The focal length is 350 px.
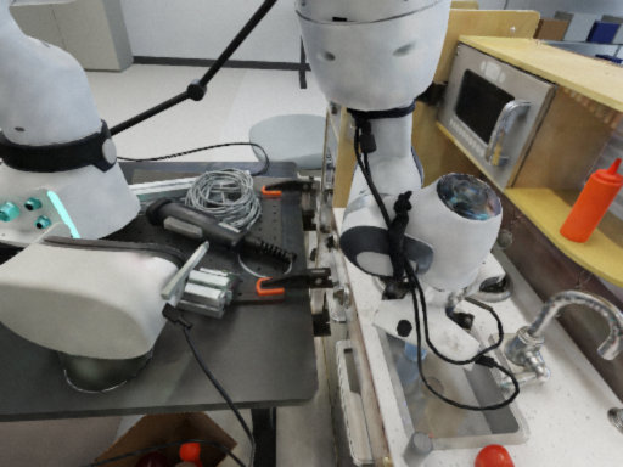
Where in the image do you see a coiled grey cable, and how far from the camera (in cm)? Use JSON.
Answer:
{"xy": [246, 197], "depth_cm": 63.8}

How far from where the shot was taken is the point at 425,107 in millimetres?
810

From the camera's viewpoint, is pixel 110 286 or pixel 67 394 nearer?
pixel 110 286

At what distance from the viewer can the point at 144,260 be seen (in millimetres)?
337

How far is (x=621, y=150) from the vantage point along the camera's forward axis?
20.73 inches

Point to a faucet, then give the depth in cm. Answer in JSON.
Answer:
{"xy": [613, 319], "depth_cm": 45.2}

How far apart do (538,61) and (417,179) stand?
0.300 metres

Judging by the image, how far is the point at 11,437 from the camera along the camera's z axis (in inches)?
38.43

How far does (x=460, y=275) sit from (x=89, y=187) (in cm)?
49.8

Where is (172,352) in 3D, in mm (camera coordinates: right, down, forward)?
(-171, 145, 433)

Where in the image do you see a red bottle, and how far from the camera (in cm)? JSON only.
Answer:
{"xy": [596, 197], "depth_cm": 43.6}

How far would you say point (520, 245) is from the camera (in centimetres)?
78.4

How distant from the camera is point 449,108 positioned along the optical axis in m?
0.768

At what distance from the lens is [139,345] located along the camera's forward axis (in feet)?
1.077

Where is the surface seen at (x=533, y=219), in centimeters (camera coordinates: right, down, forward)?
(32.6, -2.1, 51.9)

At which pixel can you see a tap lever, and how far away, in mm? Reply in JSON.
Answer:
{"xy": [526, 377], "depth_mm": 538}

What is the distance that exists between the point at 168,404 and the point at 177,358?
0.186ft

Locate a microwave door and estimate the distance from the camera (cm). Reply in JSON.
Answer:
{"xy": [483, 118], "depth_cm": 65.6}

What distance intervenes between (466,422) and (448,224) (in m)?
0.407

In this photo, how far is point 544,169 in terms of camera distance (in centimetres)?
56.7

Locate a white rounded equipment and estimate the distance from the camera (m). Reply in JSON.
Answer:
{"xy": [39, 287], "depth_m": 0.298}

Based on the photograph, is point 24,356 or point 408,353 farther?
point 408,353

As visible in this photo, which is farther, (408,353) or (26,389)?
(408,353)
